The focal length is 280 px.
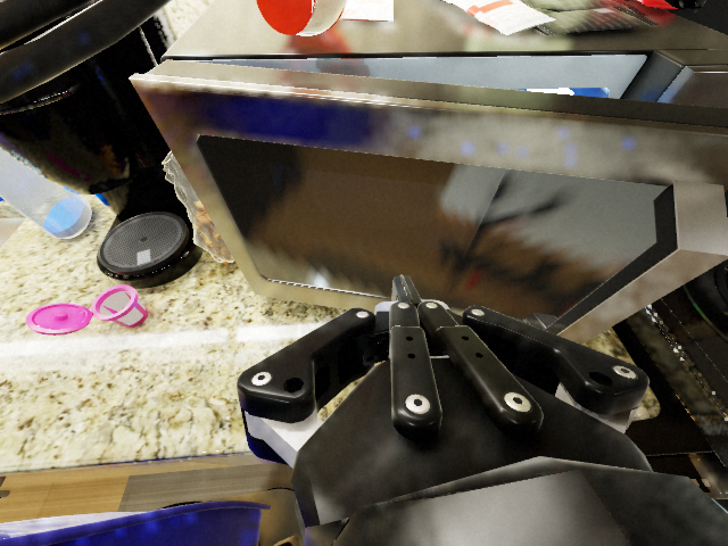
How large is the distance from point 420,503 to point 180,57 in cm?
28.8

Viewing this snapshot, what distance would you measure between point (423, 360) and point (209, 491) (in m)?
1.32

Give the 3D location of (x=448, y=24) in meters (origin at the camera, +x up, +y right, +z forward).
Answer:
(0.226, 0.077, 0.256)

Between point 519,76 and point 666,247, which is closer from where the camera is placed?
point 666,247

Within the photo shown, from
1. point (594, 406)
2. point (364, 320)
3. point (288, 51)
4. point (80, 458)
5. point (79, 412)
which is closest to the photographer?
point (594, 406)

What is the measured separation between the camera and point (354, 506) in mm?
54

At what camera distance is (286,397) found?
3.01 inches

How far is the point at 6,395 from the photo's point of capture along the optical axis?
336mm

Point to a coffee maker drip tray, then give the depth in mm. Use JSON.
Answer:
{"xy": [170, 236], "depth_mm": 433}

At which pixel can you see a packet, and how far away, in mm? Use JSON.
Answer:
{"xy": [623, 17], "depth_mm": 255}

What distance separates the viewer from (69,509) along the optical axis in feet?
3.19

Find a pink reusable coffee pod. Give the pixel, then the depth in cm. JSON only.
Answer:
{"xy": [39, 320], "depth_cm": 31.4}

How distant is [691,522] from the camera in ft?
0.10

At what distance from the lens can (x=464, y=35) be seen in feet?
0.78

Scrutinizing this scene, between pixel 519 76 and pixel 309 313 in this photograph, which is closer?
pixel 519 76

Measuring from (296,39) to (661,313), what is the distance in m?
0.50

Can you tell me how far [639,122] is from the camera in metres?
0.15

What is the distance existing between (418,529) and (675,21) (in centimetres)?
46.7

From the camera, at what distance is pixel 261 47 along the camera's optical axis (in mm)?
216

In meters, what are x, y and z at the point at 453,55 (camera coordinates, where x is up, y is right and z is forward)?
(0.167, 0.068, 0.216)
